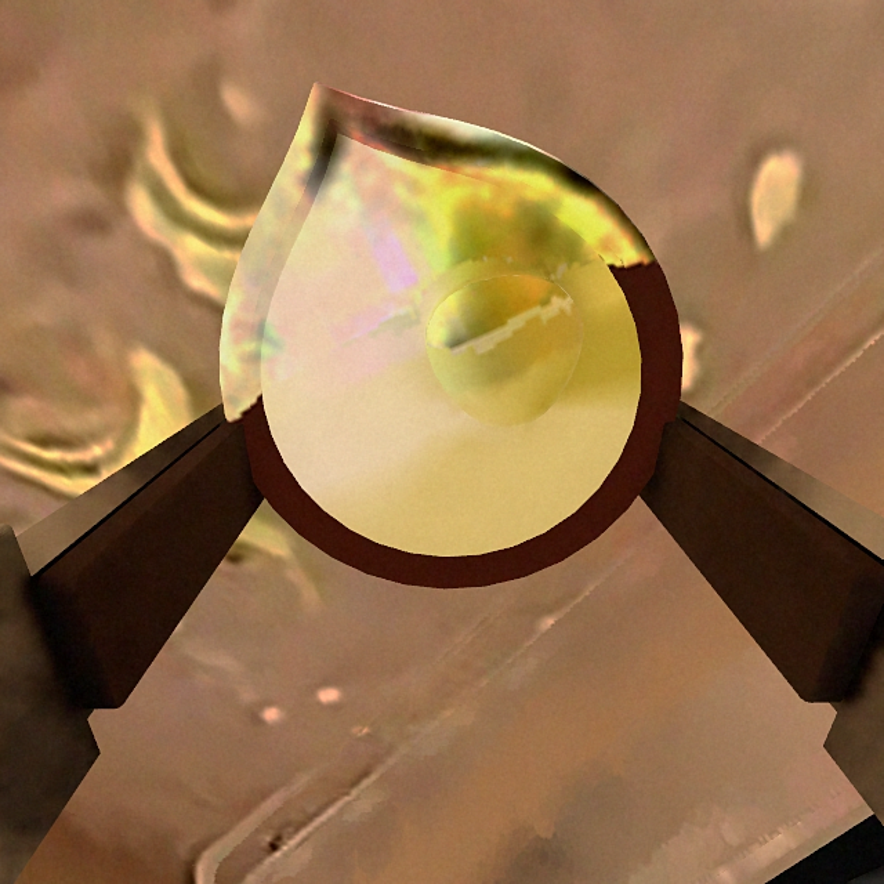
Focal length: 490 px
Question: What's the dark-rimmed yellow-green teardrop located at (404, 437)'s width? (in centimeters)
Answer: 6.7 cm

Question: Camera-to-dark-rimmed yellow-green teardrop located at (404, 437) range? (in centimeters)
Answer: 7.8 cm

